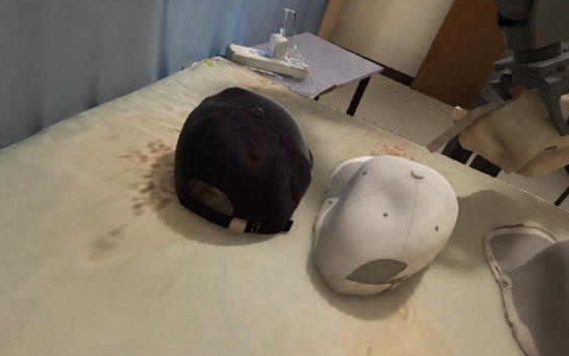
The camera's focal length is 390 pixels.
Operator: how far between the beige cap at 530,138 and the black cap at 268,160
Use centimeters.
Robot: 36
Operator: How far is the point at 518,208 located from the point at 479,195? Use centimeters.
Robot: 8
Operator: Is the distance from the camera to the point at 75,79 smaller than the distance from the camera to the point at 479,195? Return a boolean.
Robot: true
